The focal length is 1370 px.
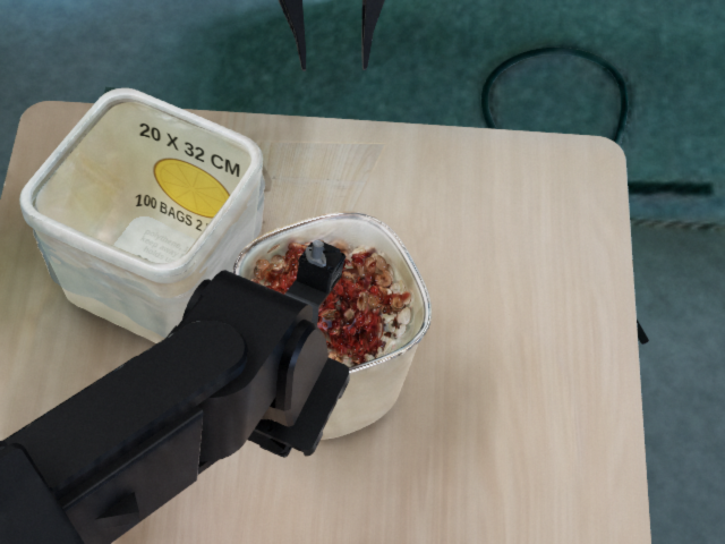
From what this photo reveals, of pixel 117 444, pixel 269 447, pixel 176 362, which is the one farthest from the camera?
pixel 269 447

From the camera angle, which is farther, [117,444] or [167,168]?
[167,168]

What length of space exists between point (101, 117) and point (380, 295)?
0.967 ft

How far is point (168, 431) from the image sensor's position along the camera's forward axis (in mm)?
728

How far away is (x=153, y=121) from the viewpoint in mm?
1195

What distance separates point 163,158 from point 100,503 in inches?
22.18

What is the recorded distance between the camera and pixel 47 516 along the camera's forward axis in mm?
656

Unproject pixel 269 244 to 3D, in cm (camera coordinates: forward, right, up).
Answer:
(112.8, -7.7, 2.3)

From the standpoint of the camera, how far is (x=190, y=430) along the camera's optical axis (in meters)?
0.739

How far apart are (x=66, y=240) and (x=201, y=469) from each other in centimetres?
37.2

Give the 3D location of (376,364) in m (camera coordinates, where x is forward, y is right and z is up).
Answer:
(1.064, 0.011, -0.072)

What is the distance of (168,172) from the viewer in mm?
1235

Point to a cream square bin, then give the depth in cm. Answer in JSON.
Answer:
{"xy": [52, 234], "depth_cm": 110.7}

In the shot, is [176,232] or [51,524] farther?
[176,232]

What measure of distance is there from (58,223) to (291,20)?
270 mm

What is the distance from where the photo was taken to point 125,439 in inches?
27.91

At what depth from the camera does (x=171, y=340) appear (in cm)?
76.3

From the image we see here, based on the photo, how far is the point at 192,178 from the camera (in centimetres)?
122.3
